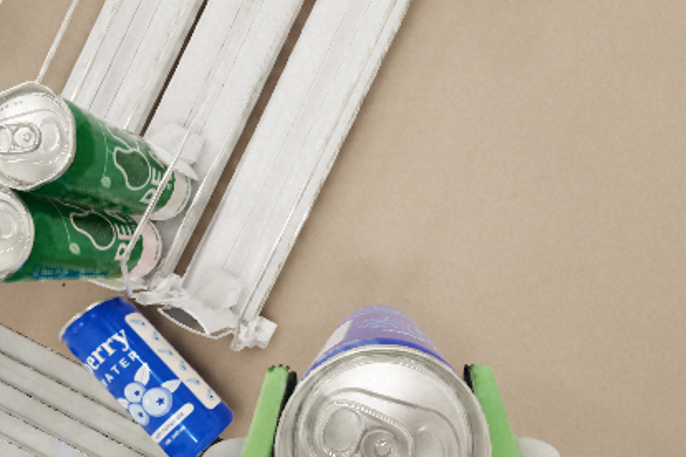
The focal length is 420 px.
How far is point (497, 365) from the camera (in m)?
0.345
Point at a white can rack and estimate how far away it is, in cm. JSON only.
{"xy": [136, 57], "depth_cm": 33.4}
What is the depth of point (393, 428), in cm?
10.1
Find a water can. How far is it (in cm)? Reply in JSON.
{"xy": [410, 424], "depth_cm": 10.3}
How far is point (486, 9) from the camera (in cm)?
34.1
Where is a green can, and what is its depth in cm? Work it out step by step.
Pixel: (25, 153)
Endpoints: (40, 195), (88, 111)
Size in pixels = sqrt((88 - 40)^2 + (195 - 111)^2) = 97 px
Real size: about 5.0 cm
Depth = focal length * real size / size in pixels = 420 * 5.0 / 97 = 21.6 cm
